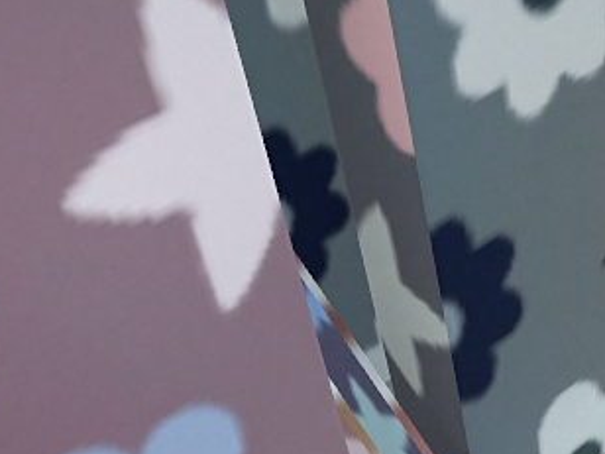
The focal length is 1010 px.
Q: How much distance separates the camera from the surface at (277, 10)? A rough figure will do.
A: 11 cm
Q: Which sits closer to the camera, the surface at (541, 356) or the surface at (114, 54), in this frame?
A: The surface at (114, 54)
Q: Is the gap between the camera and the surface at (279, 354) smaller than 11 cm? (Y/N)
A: Y
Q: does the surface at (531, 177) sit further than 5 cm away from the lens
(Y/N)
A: Y
